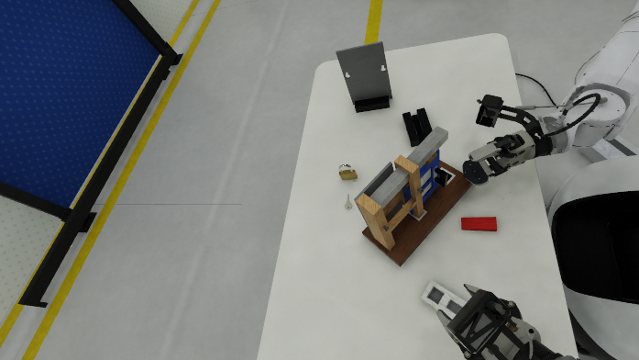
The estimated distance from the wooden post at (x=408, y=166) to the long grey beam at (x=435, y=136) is 8.2 centimeters.
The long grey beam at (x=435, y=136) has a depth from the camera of 54.6 centimeters.
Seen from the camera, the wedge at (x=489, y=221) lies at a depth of 62.9 centimeters.
